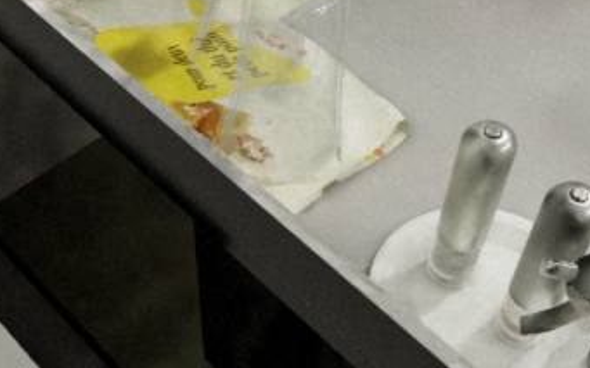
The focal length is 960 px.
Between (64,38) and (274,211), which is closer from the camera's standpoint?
(274,211)

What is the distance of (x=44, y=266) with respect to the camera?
79.74 inches

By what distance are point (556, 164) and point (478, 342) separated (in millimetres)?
264

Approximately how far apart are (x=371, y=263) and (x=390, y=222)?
0.200ft

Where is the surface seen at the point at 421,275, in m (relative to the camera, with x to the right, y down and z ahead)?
(0.133, 0.098, 1.043)

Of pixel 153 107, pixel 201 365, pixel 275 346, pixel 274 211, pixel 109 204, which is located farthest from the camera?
pixel 109 204

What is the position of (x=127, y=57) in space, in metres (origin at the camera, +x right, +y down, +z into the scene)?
(-0.214, -0.161, 1.228)

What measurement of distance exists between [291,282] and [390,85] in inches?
12.80

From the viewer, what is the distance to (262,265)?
105.2 cm

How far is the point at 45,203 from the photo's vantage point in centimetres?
213.4

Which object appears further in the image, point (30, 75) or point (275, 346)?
point (30, 75)

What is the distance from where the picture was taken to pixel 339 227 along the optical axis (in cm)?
108.2

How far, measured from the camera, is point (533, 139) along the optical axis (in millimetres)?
1173

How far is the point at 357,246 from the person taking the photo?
1.07m

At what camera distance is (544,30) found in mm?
1290

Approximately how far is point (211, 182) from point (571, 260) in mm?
371

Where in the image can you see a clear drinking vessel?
(300,6)

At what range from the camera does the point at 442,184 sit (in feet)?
3.69
